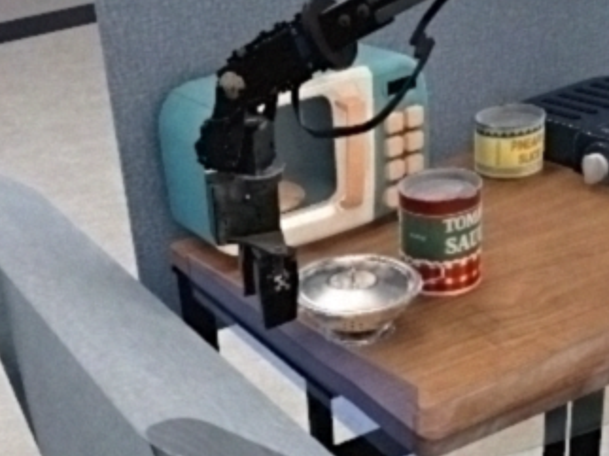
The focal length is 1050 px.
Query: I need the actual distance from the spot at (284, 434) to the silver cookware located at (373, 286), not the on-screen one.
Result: 9.7 inches.
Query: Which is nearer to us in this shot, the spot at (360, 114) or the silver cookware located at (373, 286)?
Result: The silver cookware located at (373, 286).
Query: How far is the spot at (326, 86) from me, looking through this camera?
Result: 35.9 inches.
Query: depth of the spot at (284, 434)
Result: 21.9 inches.
